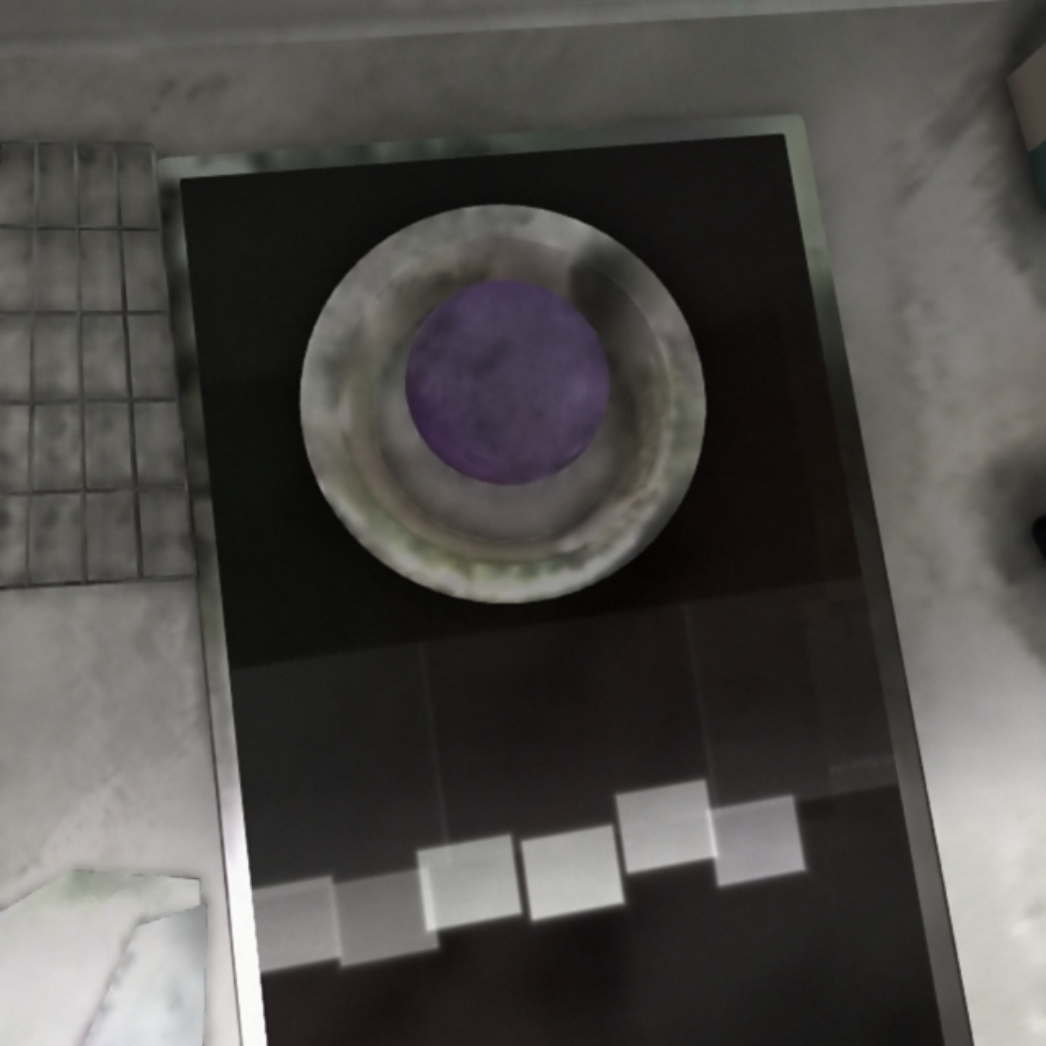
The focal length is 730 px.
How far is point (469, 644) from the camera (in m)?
0.32
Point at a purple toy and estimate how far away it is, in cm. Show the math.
Pixel: (504, 373)
Opposite edges: (405, 383), (609, 383)
Size in pixels = 609 - 405 = 204 px
Actual size: about 7.8 cm
Distance from the camera = focal length * actual size / size in pixels = 730 * 7.8 / 204 = 27.9 cm
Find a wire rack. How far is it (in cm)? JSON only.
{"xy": [190, 528], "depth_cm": 30.5}
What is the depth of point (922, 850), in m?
0.33
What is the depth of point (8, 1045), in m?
0.29
